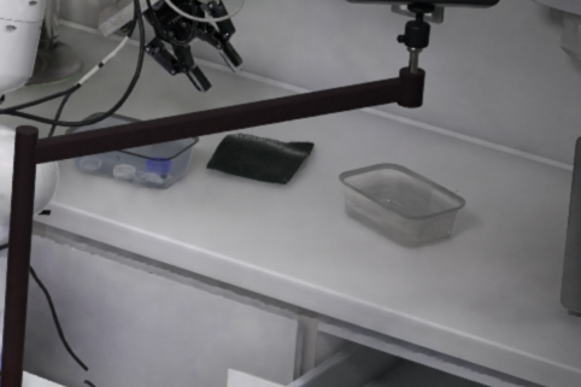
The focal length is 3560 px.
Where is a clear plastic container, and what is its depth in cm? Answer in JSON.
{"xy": [385, 204], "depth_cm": 496.6}
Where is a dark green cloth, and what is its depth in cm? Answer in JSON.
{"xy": [256, 164], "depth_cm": 505.5}
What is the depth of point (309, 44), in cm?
530.6
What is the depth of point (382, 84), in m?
4.101
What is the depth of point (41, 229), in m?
5.009
